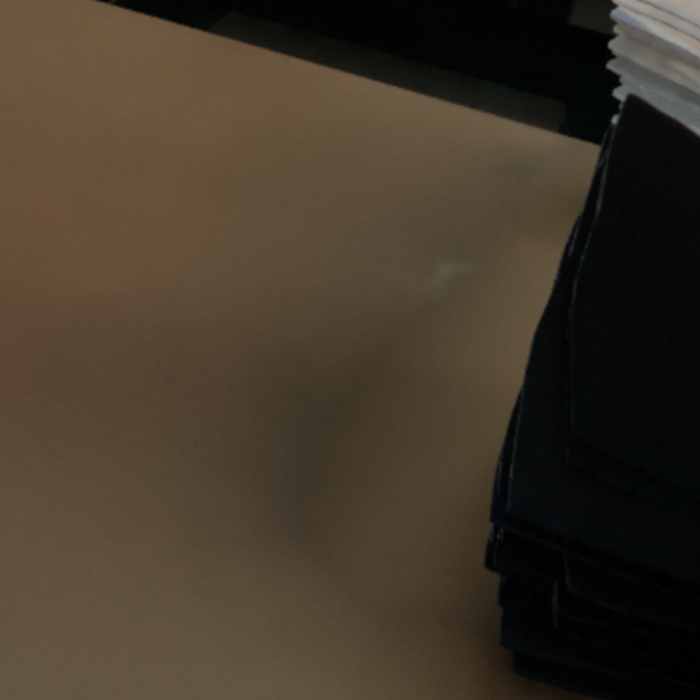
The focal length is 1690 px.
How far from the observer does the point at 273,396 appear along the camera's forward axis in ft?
2.056

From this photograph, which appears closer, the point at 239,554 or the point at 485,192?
the point at 239,554

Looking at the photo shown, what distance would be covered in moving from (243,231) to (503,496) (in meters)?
0.282

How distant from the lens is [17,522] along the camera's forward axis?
537 millimetres

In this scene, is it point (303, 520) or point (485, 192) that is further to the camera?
point (485, 192)

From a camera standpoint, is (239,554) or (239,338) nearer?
(239,554)

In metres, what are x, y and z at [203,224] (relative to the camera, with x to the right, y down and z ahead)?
(-0.064, -0.054, 0.735)

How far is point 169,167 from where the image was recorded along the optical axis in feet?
2.548

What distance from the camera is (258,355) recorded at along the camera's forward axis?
650 mm

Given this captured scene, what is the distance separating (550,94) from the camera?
1.347m

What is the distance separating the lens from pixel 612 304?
50.4cm

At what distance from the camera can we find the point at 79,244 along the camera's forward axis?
699 mm

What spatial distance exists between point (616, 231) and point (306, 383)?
0.162 meters

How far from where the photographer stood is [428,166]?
83.0 centimetres

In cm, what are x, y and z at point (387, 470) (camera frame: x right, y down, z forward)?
(1.3, 4.3, 59.9)

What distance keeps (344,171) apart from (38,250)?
0.580 feet

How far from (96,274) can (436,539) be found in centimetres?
19.6
